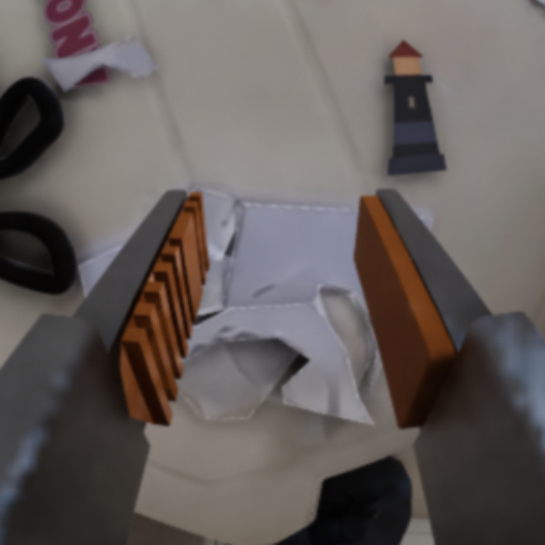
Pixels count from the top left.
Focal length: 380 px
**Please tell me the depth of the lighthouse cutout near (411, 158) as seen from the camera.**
~13cm

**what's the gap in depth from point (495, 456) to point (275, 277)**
~11cm

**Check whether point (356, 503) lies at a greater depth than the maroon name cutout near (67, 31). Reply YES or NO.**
YES

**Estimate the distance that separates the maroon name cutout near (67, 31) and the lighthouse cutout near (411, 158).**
~15cm

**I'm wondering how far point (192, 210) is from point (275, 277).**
~8cm

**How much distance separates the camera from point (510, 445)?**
~2cm

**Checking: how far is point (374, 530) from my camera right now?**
~68cm

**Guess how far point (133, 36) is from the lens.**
~12cm

